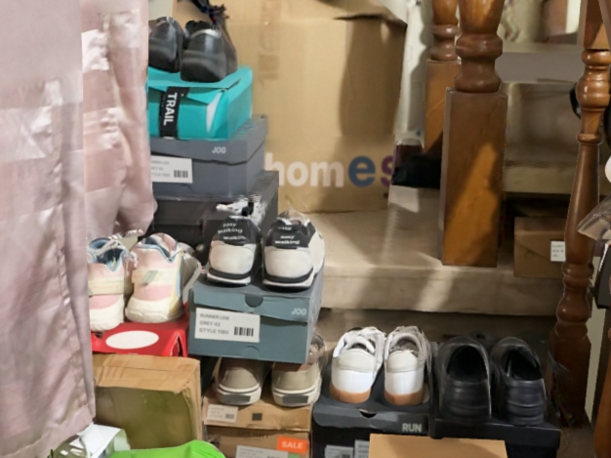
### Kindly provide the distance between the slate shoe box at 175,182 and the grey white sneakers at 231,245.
roughly 0.4m

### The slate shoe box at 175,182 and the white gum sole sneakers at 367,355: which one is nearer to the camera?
the white gum sole sneakers

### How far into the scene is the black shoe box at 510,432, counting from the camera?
roughly 1.4m

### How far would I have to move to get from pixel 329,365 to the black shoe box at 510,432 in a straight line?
roughly 0.4m

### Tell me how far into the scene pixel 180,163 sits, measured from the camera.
roughly 1.8m

